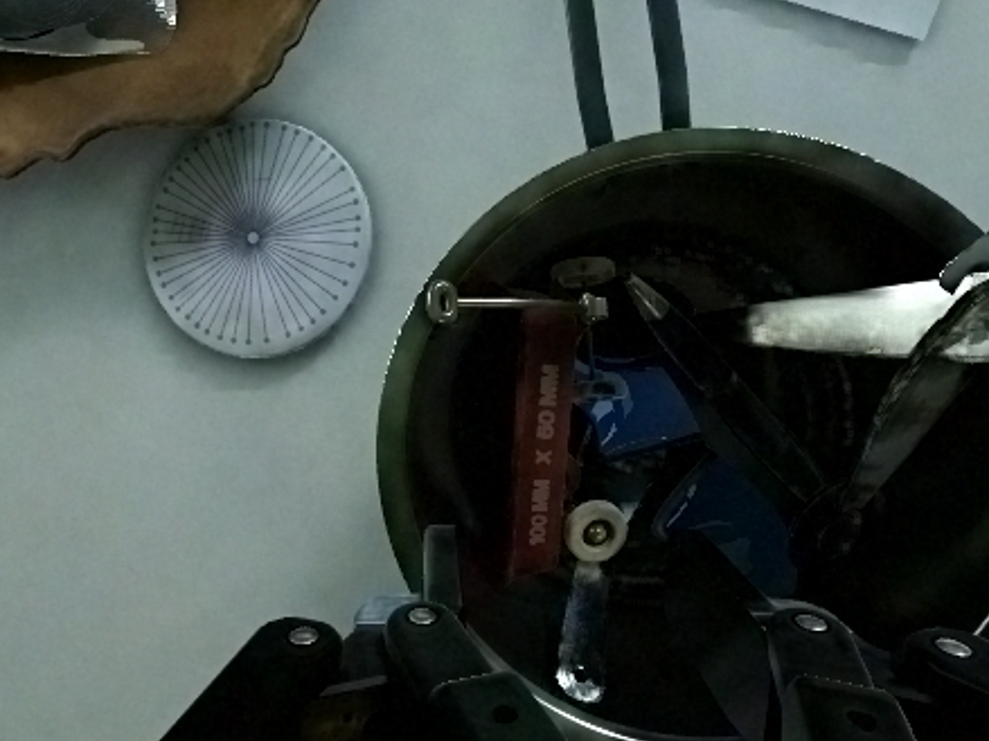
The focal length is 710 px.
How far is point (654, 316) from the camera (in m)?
0.213
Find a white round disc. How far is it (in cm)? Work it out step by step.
Location: (244, 251)
Edges: (257, 119), (257, 357)
Span in pixels = 357 - 119 = 238 px
Actual span ~ 10.2 cm
Distance = focal length * actual span / span in pixels = 710 * 10.2 / 238 = 30.4 cm
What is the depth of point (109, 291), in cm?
32.9
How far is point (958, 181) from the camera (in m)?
0.269
